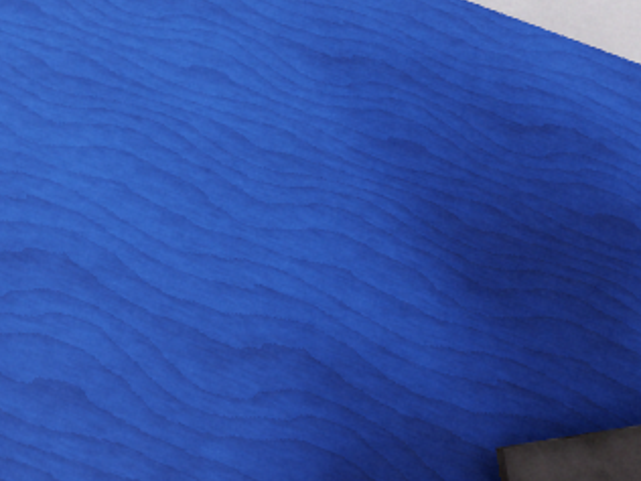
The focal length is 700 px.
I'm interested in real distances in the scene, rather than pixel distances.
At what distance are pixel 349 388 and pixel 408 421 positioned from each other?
0.050 feet

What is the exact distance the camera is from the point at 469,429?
0.15 metres

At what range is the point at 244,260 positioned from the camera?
179 mm

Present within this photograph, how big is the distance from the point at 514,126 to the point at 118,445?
147mm

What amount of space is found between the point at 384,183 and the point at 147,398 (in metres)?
0.09

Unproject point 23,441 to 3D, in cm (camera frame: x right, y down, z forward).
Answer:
(-6.2, 4.3, 14.6)

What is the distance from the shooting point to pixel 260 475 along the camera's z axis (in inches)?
5.71

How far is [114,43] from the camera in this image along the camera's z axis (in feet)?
0.73

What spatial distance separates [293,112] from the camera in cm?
21.2

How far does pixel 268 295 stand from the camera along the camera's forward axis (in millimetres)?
173

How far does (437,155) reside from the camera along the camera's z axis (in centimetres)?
20.7

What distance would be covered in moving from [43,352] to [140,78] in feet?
0.30

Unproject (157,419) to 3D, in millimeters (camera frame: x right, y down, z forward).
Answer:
(-35, 39, 151)

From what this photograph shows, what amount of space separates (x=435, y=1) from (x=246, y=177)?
4.13 inches

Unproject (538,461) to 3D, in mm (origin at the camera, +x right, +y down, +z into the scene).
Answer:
(48, 49, 147)

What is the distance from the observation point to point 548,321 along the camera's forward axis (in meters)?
0.17

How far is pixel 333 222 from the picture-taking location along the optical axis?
18.9 centimetres

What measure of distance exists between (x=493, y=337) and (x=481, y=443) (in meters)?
0.03
